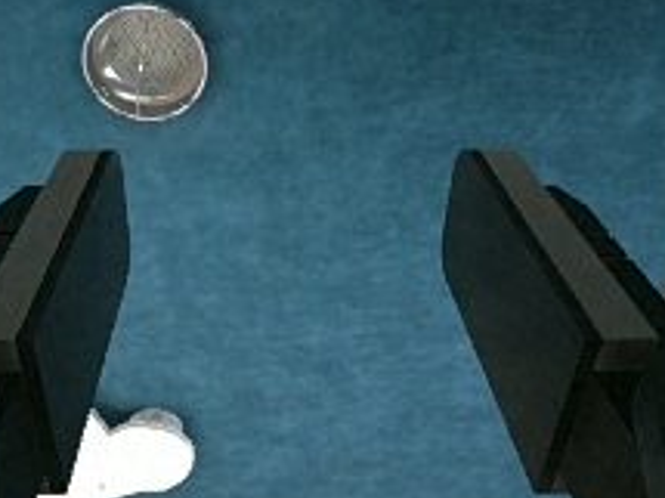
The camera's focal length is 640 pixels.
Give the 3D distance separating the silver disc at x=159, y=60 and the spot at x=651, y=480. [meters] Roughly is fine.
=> 0.25 metres
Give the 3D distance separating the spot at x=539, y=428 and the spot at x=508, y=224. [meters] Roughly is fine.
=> 0.02 metres
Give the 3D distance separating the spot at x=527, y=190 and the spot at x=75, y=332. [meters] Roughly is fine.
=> 0.05 metres
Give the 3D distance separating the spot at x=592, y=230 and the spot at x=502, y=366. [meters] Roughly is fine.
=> 0.02 metres
